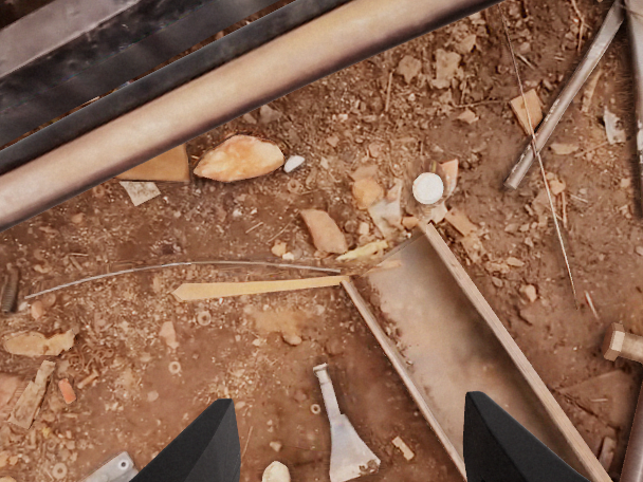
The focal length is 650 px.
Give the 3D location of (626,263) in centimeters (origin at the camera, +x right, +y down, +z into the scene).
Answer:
(33.1, 2.5, 70.6)

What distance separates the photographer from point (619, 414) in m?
0.68

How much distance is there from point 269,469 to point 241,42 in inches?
22.97

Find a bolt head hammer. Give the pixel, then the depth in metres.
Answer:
(638, 467), 0.639 metres

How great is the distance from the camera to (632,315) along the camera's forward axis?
0.69 meters

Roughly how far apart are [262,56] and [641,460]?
23.48 inches

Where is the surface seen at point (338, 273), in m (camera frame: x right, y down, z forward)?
(0.020, 0.038, 0.763)

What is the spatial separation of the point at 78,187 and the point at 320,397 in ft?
1.71

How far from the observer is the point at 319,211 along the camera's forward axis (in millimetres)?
780

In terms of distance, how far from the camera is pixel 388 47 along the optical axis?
237mm

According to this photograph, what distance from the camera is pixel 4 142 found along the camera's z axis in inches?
13.39

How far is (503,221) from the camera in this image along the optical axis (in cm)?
74.0

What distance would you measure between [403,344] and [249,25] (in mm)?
535

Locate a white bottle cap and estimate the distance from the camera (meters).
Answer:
[428,187], 0.749 meters

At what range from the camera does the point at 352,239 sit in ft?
2.52

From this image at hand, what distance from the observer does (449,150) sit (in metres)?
0.77

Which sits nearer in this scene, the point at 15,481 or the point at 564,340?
the point at 564,340

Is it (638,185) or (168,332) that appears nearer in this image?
(638,185)

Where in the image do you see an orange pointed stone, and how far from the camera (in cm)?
(256,154), 78.3 cm

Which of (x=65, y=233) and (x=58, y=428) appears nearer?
(x=58, y=428)

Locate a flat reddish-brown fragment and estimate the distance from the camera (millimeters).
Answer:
[319,230], 775 millimeters
